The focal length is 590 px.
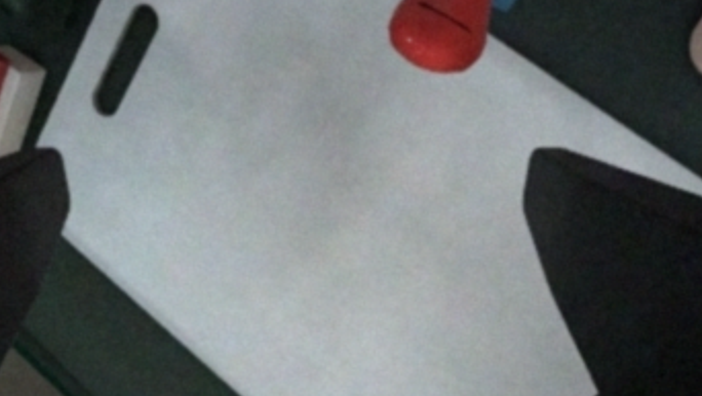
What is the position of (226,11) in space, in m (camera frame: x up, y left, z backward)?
(0.108, 0.072, -0.326)

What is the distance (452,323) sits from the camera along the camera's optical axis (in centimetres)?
34.1

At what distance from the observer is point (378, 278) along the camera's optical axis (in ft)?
1.14

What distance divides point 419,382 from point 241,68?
0.21m

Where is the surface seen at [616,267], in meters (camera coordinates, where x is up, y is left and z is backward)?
(-0.007, -0.029, -0.068)

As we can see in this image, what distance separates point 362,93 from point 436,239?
0.294 ft

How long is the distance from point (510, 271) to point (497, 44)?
0.393 ft

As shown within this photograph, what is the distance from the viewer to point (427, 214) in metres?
0.33

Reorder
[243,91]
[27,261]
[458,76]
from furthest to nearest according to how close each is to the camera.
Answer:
1. [243,91]
2. [458,76]
3. [27,261]

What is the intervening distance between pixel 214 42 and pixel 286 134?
2.73 inches

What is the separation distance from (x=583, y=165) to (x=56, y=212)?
73mm

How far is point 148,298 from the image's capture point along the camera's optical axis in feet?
1.32

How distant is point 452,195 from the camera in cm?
32.0

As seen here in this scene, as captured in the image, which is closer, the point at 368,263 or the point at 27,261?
the point at 27,261

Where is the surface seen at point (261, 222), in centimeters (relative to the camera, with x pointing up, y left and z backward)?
(-1.5, 5.6, -35.9)

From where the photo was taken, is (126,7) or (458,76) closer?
(458,76)

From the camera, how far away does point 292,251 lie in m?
0.36

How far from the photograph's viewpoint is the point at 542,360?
0.33m

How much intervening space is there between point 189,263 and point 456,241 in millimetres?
174

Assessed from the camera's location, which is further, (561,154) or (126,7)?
(126,7)

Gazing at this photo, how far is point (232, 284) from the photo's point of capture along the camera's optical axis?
0.38 m

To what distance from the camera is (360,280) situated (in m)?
0.35

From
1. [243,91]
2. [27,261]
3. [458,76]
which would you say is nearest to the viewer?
[27,261]
